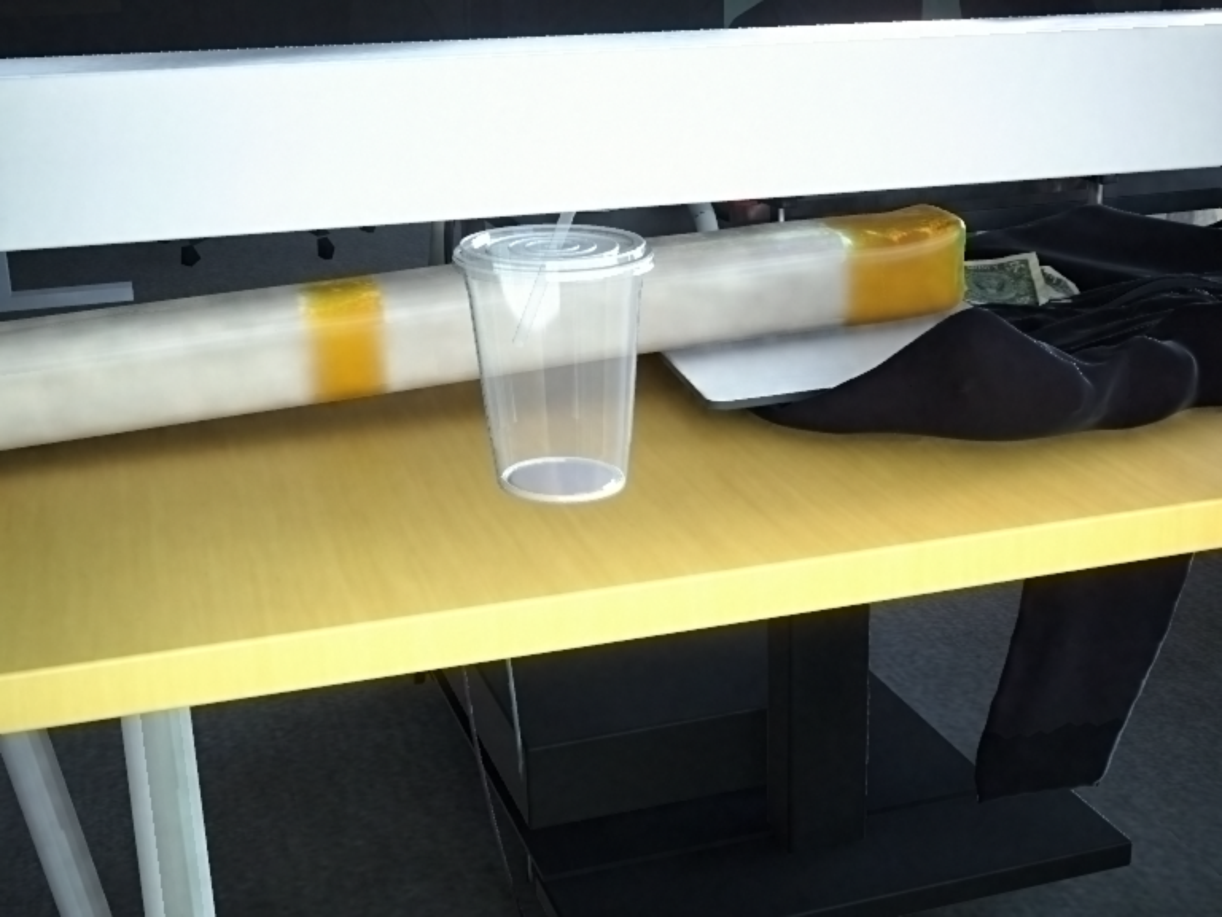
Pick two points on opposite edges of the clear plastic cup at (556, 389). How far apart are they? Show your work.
Actual span: about 7.1 cm
Opposite edges: (482, 390), (634, 389)
Apparent span = sqrt((634 - 482)^2 + (390 - 389)^2) = 152 px
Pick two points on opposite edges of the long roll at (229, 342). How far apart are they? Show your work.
Actual span: about 6.7 cm
Opposite edges: (222, 293), (240, 413)
Apparent span = sqrt((240 - 222)^2 + (413 - 293)^2) = 121 px
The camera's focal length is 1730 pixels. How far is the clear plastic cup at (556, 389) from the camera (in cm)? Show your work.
Depth = focal length * actual span / apparent span = 1730 * 7.1 / 152 = 80.8 cm
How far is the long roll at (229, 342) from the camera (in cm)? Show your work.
Depth = focal length * actual span / apparent span = 1730 * 6.7 / 121 = 95.8 cm
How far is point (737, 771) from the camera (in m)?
1.721
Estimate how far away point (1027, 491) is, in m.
0.812
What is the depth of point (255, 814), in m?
1.922
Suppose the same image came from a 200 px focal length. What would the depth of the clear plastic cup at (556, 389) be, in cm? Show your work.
Depth = focal length * actual span / apparent span = 200 * 7.1 / 152 = 9.3 cm
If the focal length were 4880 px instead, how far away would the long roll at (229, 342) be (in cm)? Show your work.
Depth = focal length * actual span / apparent span = 4880 * 6.7 / 121 = 270.2 cm
